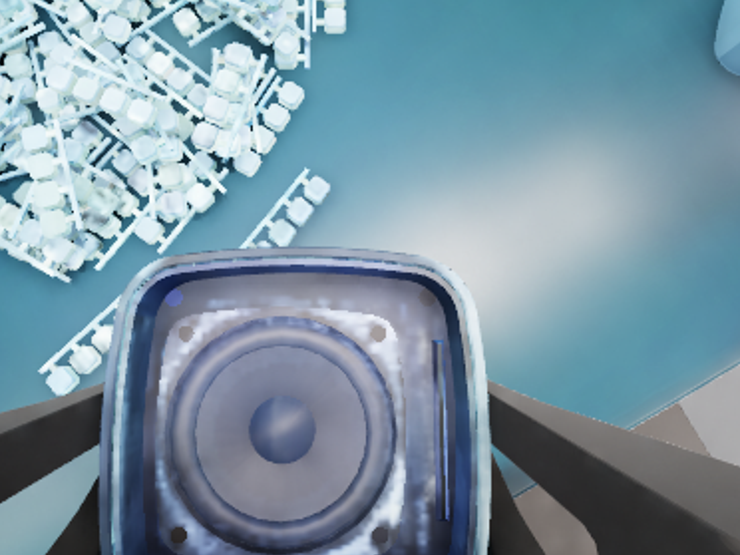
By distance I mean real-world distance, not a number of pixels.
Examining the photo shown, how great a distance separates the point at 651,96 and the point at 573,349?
133mm

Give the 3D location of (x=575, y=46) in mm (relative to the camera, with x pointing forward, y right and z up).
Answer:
(227, 101, 114)

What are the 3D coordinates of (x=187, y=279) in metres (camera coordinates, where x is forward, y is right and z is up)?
(0.087, -0.040, -0.001)

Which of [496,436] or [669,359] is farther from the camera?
[669,359]

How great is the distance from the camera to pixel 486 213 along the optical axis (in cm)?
20.8

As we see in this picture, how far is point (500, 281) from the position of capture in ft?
0.66

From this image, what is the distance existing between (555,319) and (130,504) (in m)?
0.18

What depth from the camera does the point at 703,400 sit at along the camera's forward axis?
926 millimetres

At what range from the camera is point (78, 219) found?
16.8cm

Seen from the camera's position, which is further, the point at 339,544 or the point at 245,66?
the point at 245,66

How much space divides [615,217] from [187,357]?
0.676 feet

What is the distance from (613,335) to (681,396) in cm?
4.0

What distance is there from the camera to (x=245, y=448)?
0.08m

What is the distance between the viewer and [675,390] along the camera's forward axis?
0.20 m

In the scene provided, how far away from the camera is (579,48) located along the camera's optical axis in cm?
22.7

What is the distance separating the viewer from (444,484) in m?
0.09

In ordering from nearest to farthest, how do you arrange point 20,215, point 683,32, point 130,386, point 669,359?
point 130,386 < point 20,215 < point 669,359 < point 683,32
